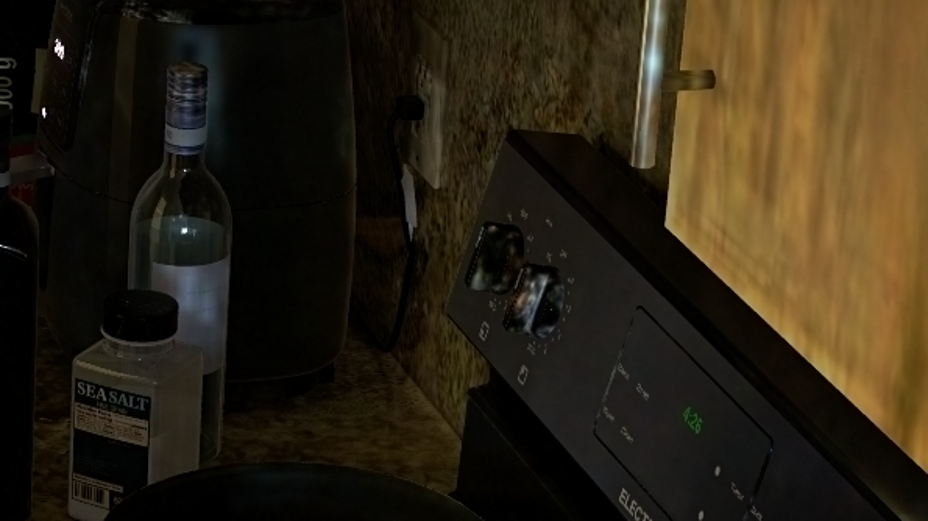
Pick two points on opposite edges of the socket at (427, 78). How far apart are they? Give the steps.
Real span ≈ 12.4 cm
Endpoints: (421, 176), (431, 23)
Apparent span = √((431 − 421)² + (176 − 23)²) = 153 px
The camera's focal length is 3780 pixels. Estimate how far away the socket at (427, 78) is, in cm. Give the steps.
Distance = focal length × real span ÷ apparent span = 3780 × 12.4 ÷ 153 = 306.4 cm
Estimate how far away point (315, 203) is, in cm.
292.1
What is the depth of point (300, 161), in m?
2.903
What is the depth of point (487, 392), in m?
2.671
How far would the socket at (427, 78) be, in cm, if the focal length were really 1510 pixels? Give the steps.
Distance = focal length × real span ÷ apparent span = 1510 × 12.4 ÷ 153 = 122.4 cm
